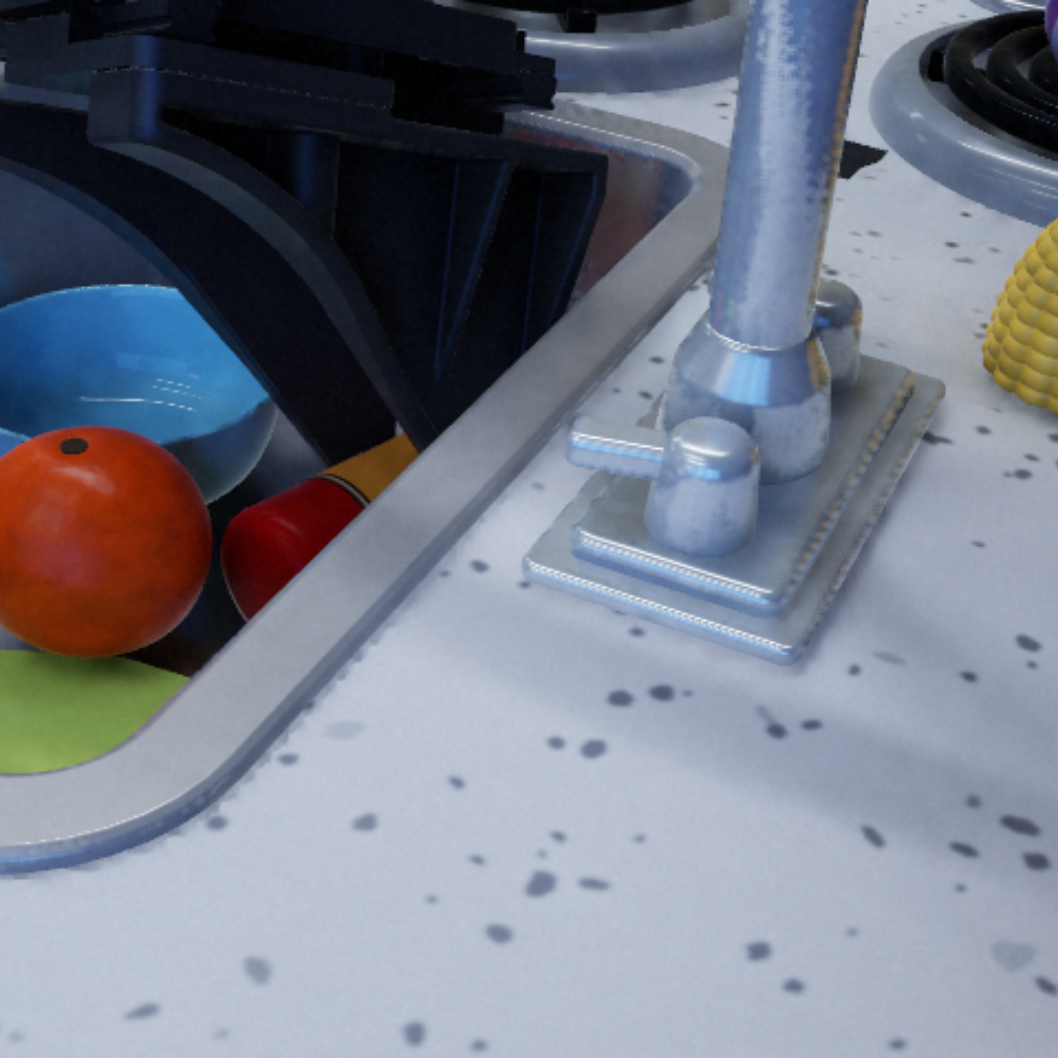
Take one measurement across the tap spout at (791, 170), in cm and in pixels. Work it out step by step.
Physical size: about 1.7 cm
Edges: (727, 160), (837, 178)
Size in the image = sqrt((837 - 727)^2 + (178 - 160)^2) = 111 px
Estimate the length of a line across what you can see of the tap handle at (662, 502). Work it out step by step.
Physical size: about 1.8 cm
Edges: (662, 430), (662, 544)
Size in the image = 544 - 430 = 114 px
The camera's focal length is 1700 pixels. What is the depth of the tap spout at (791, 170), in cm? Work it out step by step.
Distance from the camera = focal length * physical size / size in the image = 1700 * 1.7 / 111 = 26.0 cm
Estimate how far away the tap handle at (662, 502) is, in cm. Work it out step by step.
Distance from the camera = focal length * physical size / size in the image = 1700 * 1.8 / 114 = 26.8 cm
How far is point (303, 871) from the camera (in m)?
0.211
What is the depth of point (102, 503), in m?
0.330
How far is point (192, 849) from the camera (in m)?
0.212
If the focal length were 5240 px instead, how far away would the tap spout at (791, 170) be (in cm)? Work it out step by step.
Distance from the camera = focal length * physical size / size in the image = 5240 * 1.7 / 111 = 80.3 cm
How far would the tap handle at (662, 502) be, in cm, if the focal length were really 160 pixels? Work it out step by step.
Distance from the camera = focal length * physical size / size in the image = 160 * 1.8 / 114 = 2.5 cm
